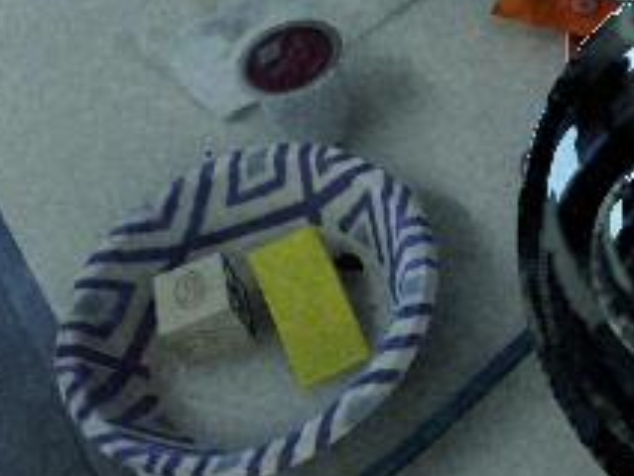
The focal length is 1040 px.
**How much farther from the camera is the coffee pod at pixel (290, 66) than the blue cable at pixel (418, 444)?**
About 3.7 inches.

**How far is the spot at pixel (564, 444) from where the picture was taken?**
It's roughly 14.6 inches from the lens.

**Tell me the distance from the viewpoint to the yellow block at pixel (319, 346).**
About 16.5 inches from the camera.

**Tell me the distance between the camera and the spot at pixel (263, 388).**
Maybe 16.8 inches.

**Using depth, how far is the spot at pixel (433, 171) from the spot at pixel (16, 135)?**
Roughly 9.1 inches in a straight line.

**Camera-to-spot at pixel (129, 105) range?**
21.7 inches from the camera.

